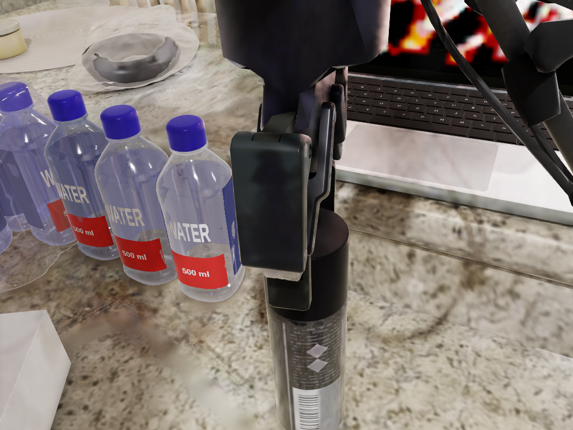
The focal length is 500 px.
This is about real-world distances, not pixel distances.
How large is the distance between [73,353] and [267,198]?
1.108 feet

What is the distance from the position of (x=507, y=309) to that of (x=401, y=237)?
10.6 centimetres

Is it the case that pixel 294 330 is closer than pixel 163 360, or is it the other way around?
pixel 294 330

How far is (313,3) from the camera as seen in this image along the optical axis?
183 millimetres

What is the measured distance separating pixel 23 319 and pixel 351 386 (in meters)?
0.262

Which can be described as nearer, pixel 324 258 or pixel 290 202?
pixel 290 202

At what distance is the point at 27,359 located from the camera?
35.9 centimetres

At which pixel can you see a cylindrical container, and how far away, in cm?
(301, 354), 31.0 cm

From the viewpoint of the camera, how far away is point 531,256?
1.206 ft

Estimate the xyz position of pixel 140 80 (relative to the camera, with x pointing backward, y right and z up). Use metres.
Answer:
(-0.625, -0.182, 0.166)

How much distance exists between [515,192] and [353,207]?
12.3cm

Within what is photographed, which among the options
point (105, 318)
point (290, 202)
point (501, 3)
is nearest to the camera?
point (501, 3)

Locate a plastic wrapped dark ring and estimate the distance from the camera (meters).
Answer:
(117,59), 0.632 meters

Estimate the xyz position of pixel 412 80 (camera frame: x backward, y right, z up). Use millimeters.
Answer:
(-571, 143, 153)

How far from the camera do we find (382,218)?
41.2 cm

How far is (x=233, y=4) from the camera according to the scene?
196 mm

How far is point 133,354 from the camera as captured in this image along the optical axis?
1.443 feet

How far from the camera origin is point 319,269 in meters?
0.270

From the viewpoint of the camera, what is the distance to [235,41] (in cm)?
20.4
